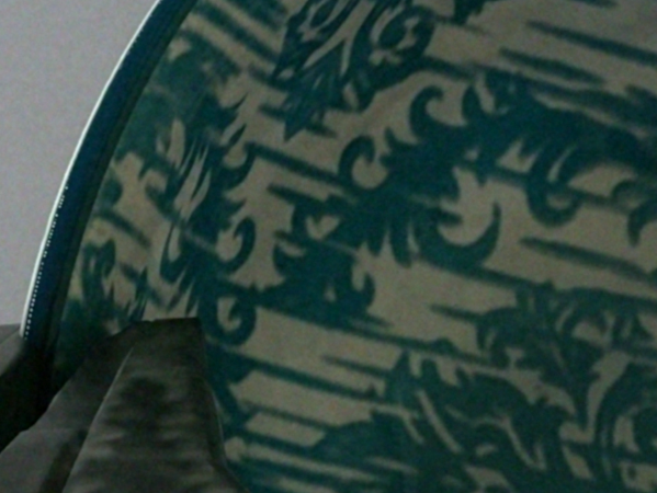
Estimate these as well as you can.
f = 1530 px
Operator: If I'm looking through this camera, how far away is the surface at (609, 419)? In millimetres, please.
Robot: 154 millimetres.
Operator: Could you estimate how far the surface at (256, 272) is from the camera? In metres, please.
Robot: 0.133 metres.
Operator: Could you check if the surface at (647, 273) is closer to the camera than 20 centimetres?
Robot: Yes.
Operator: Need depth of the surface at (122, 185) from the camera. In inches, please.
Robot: 3.8 inches.
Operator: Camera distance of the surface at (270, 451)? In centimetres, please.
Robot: 13.7 centimetres.
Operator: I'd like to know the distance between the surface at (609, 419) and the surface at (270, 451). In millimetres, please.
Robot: 37 millimetres.
